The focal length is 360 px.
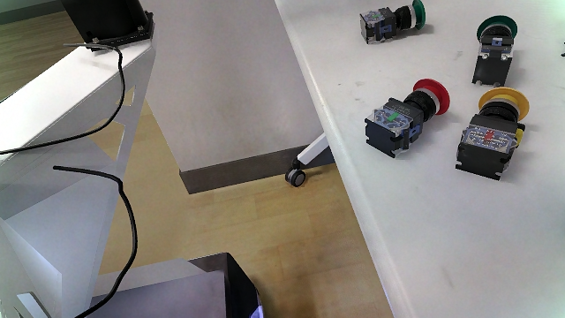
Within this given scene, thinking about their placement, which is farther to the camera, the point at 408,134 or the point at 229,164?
the point at 229,164

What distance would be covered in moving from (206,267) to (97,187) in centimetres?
52.5

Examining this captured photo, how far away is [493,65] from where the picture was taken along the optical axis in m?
0.35

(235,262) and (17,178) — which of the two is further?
(235,262)

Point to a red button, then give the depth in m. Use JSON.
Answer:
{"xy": [398, 125], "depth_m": 0.302}

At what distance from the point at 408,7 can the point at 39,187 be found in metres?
0.50

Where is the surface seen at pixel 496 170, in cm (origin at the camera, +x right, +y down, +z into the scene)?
(16.3, 0.9, 27.6)

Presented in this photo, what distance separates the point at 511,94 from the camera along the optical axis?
303mm

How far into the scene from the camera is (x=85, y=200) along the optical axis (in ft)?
1.55

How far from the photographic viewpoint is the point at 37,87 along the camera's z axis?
1.649ft

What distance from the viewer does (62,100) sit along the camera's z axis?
1.498 feet

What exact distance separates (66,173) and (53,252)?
97 mm

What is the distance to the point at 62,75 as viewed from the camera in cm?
51.6

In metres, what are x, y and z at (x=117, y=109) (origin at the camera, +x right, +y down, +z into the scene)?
(-0.191, -0.058, 0.419)

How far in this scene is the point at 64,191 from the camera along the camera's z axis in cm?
44.5

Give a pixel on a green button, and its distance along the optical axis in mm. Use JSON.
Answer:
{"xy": [372, 33], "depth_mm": 464}

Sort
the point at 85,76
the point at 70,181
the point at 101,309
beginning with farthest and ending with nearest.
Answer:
the point at 101,309, the point at 85,76, the point at 70,181

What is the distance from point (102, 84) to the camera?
1.550 feet

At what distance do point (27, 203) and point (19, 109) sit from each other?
0.435 feet
